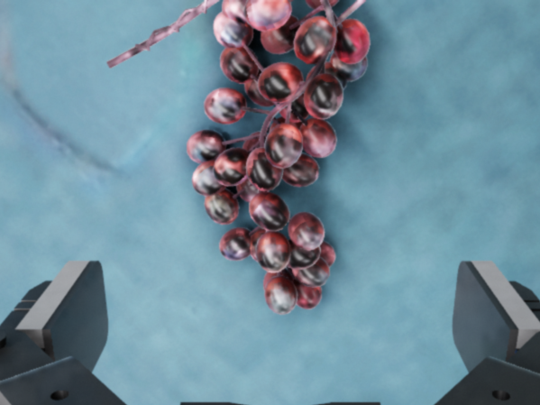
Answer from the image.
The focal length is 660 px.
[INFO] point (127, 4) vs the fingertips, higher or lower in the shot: higher
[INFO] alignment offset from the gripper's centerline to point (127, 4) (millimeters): 67 left, 63 up
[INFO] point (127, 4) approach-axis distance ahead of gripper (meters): 0.158
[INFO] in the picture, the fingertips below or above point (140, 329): above
